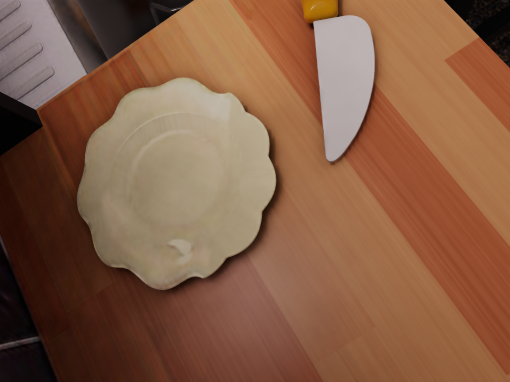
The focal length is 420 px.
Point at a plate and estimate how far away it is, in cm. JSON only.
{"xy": [141, 192], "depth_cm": 20.0}
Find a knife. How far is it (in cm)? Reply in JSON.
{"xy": [350, 87], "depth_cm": 18.7}
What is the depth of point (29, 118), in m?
0.22
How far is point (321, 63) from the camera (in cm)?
19.1
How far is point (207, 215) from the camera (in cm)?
19.1
